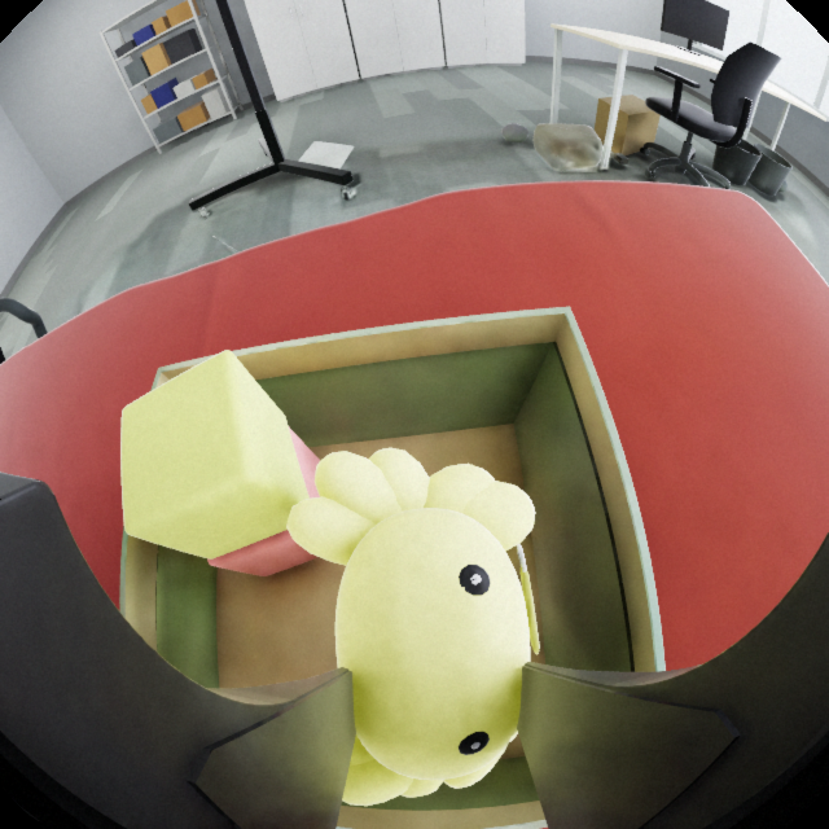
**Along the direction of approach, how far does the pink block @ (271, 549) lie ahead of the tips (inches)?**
2.8 inches

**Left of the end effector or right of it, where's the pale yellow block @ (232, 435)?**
left

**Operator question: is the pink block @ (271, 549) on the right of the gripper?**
no

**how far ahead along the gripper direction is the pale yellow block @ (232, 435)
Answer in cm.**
3.4 centimetres

